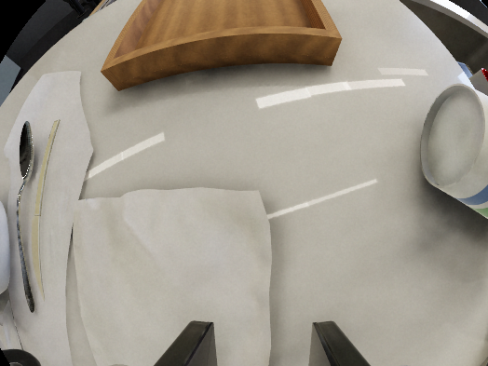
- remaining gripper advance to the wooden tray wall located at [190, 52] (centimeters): 1.9
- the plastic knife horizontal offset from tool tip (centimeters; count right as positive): -17.8
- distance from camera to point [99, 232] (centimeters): 9.2
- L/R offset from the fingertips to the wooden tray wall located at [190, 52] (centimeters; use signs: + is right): -4.2
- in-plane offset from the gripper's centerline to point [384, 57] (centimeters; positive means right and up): [9.5, 16.9]
